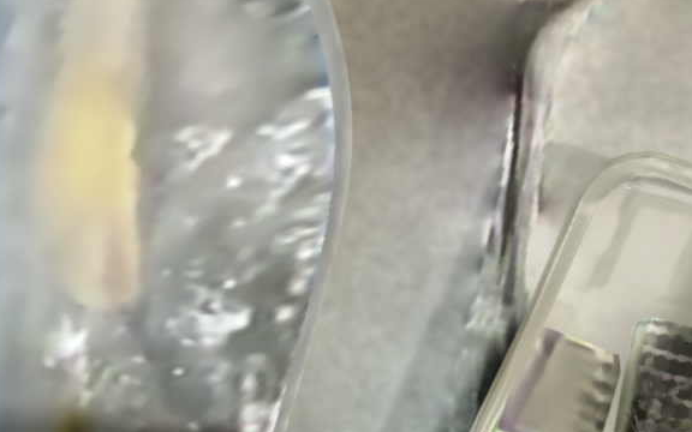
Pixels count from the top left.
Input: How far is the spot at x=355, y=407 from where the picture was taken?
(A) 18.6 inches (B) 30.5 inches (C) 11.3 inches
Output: (C)
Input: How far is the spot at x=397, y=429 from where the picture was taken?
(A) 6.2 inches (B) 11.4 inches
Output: (B)
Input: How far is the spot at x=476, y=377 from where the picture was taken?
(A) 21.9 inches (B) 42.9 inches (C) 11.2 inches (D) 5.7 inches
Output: (C)
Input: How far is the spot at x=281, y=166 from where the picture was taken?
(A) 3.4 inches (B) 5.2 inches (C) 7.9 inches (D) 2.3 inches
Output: (B)
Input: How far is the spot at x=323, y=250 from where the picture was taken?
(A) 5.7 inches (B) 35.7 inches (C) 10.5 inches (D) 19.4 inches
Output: (A)
